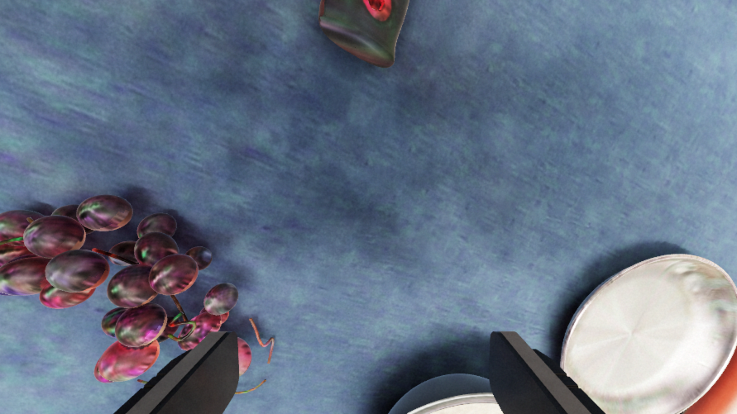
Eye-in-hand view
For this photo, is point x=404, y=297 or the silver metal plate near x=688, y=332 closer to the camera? point x=404, y=297
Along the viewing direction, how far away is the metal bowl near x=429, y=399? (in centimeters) 15.6
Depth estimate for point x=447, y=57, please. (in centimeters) 14.3
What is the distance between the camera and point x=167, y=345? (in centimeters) 16.4
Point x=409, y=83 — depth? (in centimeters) 14.4
